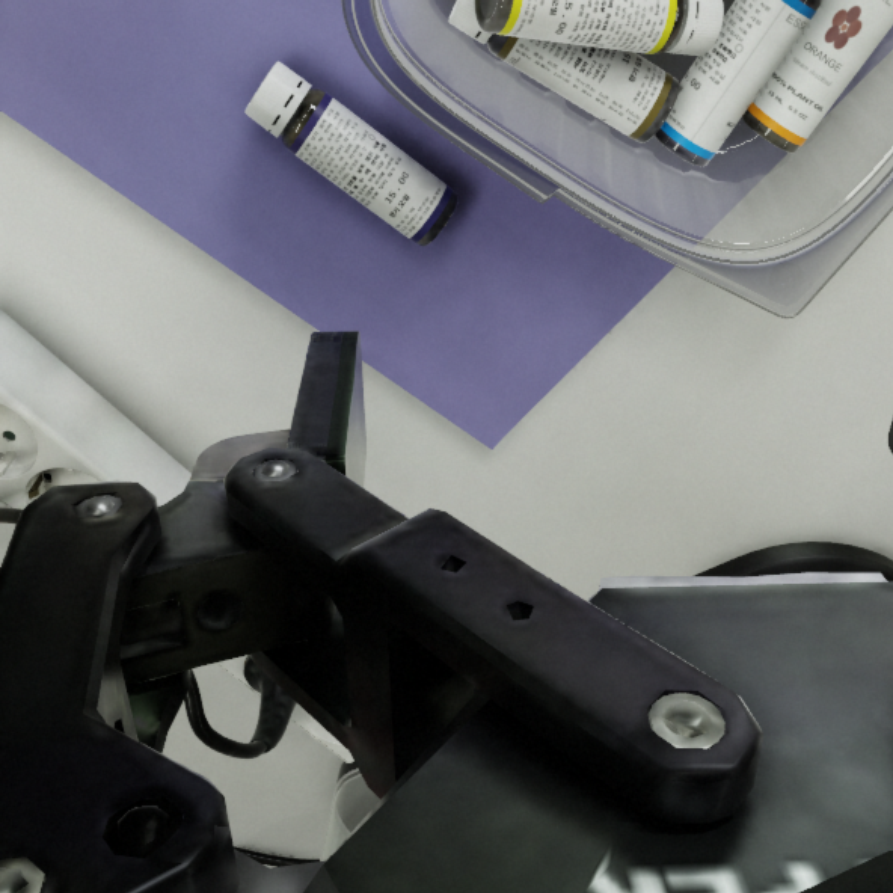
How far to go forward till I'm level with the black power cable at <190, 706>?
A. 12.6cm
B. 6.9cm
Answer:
A. 12.6cm
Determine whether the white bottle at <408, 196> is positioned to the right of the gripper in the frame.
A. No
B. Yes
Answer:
A. No
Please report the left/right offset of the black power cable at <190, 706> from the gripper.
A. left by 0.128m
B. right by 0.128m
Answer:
A. left by 0.128m
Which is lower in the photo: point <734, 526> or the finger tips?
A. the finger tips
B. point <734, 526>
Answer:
B. point <734, 526>
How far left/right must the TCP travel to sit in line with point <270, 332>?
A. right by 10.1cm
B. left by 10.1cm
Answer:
B. left by 10.1cm
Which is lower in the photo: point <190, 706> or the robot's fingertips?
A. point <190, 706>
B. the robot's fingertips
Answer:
A. point <190, 706>
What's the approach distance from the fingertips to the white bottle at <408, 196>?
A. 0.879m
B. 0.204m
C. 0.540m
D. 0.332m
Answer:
B. 0.204m
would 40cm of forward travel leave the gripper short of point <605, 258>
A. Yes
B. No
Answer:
B. No
